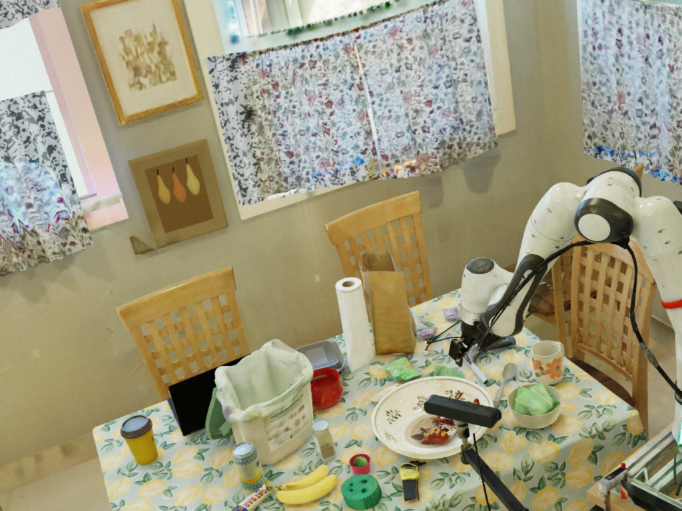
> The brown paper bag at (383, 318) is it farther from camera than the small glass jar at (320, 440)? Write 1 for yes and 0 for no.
1
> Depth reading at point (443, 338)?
~2.78 m.
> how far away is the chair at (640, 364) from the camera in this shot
~2.75 m.
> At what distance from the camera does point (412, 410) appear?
~2.45 m.
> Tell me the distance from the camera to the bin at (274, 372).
~2.48 m.
